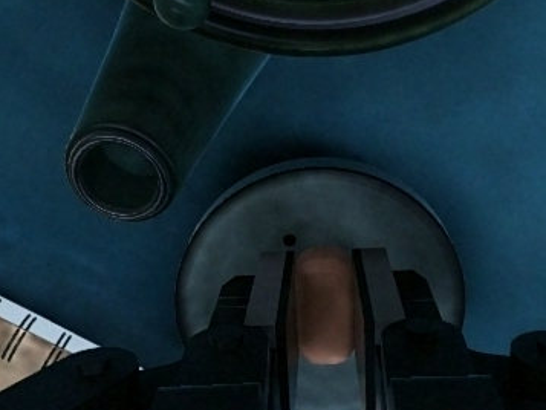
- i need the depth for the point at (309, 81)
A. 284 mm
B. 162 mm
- B
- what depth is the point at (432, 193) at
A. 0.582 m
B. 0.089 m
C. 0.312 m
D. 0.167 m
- D
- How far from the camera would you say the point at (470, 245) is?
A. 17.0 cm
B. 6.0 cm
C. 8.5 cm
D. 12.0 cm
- A
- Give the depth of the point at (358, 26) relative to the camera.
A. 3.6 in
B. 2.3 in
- A
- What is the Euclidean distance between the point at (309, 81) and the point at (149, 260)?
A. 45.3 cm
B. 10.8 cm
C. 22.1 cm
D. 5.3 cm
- D
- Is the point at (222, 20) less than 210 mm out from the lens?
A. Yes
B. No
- A
